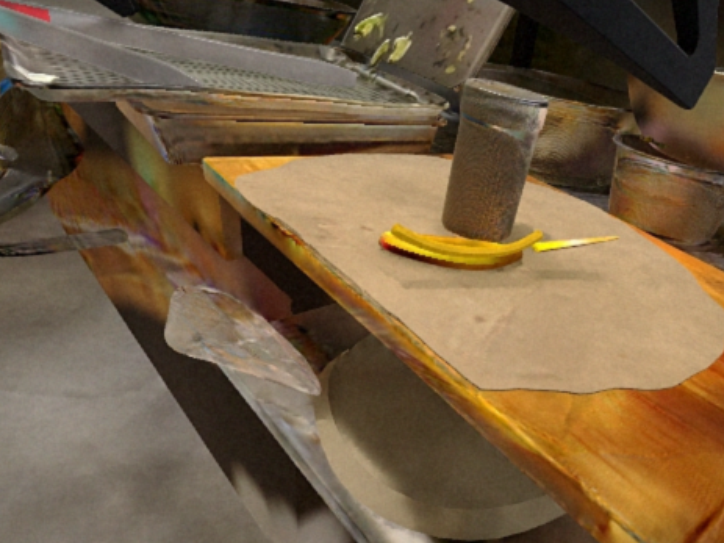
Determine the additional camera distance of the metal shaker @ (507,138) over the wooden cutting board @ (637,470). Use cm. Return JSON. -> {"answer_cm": 15.7}
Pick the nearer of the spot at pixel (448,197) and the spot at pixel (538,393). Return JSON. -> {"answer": "spot at pixel (538,393)"}
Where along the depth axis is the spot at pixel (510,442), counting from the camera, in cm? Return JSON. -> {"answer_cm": 21.9}
